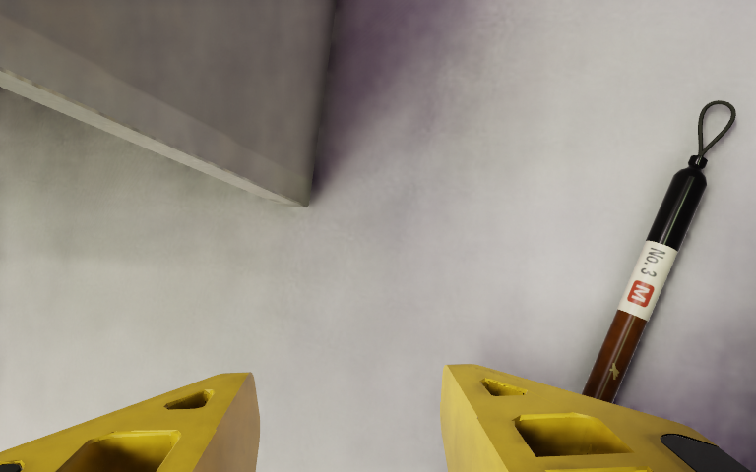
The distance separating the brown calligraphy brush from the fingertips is 0.115 m.
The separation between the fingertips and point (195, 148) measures 0.095 m.
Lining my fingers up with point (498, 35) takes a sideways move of 0.054 m to the right.
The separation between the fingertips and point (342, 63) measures 0.159 m.
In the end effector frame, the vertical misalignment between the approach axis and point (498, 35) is 0.033 m up.
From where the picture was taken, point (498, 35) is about 0.200 m away.
